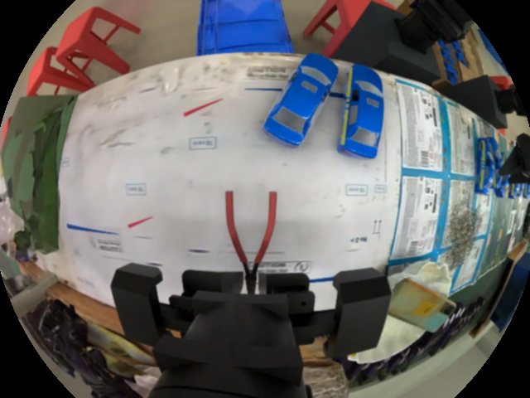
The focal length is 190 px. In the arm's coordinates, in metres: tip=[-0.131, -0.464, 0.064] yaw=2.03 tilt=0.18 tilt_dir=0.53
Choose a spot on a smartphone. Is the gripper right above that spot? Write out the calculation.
Smartphone: pixel (426, 308)
Where the gripper would land: (252, 273)
Error right in the image ≈ 0.303 m
Error up in the image ≈ -0.121 m
Image right, in the arm's axes = (cos(yaw), sin(yaw)) = (cos(2.03), sin(2.03)) = (-0.443, 0.896)
Image up, in the arm's axes = (-sin(yaw), cos(yaw)) = (-0.896, -0.443)
Move = error right × image right + error up × image up = 0.303 × (-0.443, 0.896) + (-0.121) × (-0.896, -0.443) = (-0.026, 0.325) m
Goal = tip + move = (-0.131, -0.464) + (-0.026, 0.325) = (-0.157, -0.139) m
Distance to move = √((-0.026)² + 0.325²) = 0.326 m
Lined up (within 0.02 m)? 0.326 ≥ 0.02, so no
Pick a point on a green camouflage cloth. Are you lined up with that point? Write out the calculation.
Green camouflage cloth: pixel (56, 157)
Where the gripper would land: (252, 273)
Error right in the image ≈ -0.401 m
Error up in the image ≈ 0.155 m
Image right, in the arm's axes = (cos(yaw), sin(yaw)) = (cos(2.03), sin(2.03)) = (-0.443, 0.896)
Image up, in the arm's axes = (-sin(yaw), cos(yaw)) = (-0.896, -0.443)
Move = error right × image right + error up × image up = -0.401 × (-0.443, 0.896) + 0.155 × (-0.896, -0.443) = (0.039, -0.428) m
Goal = tip + move = (-0.131, -0.464) + (0.039, -0.428) = (-0.092, -0.892) m
Distance to move = √(0.039² + (-0.428)²) = 0.430 m
Lined up (within 0.02 m)? 0.430 ≥ 0.02, so no
